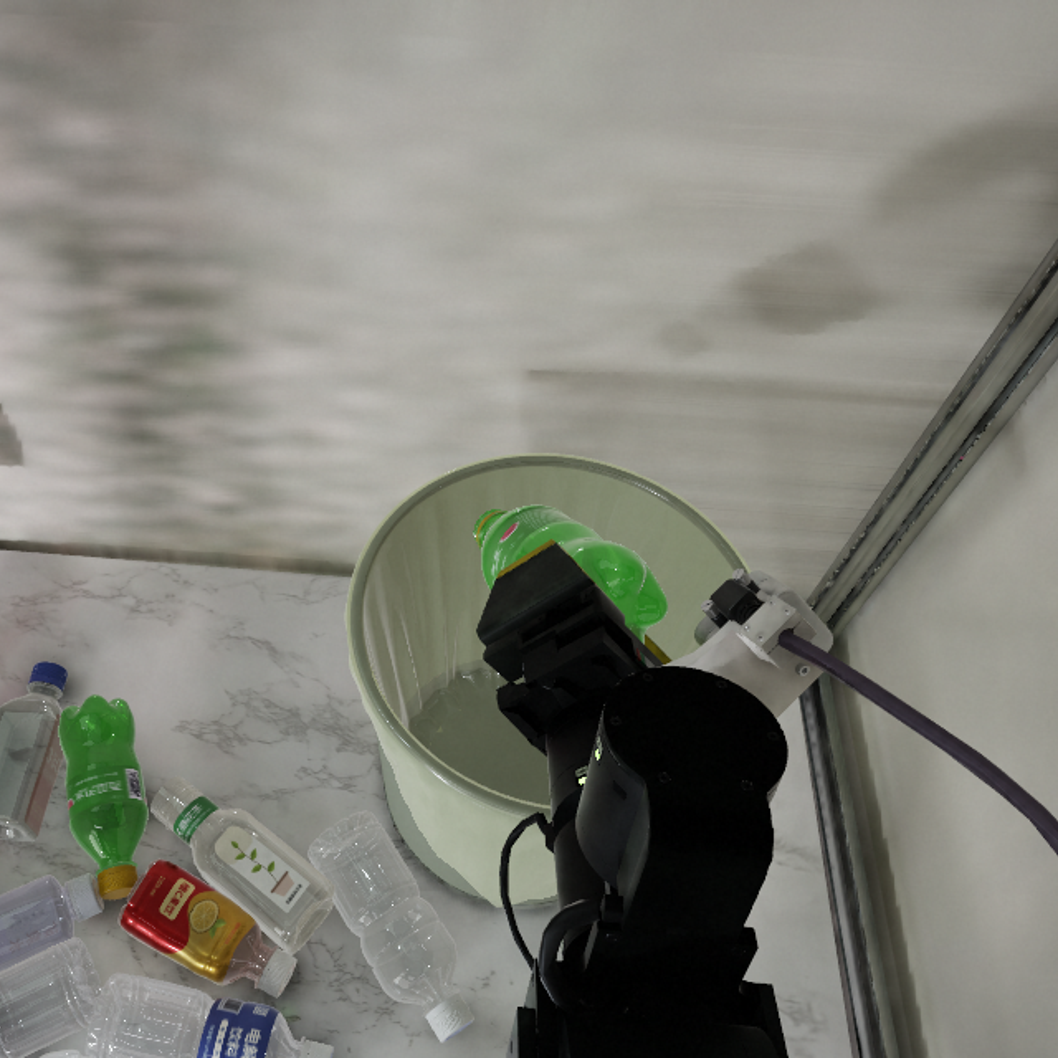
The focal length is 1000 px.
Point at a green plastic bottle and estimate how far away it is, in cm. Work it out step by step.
Location: (91, 733)
Opposite edges: (93, 694), (115, 872)
Span in the image = √((115 - 93)² + (872 - 694)²) = 179 px
Real span ≈ 14.6 cm
Depth = focal length · real span / span in the image = 1000 · 14.6 / 179 = 81.6 cm
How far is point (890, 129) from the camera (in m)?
0.563
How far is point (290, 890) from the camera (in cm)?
75.3
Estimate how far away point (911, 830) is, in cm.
81.0
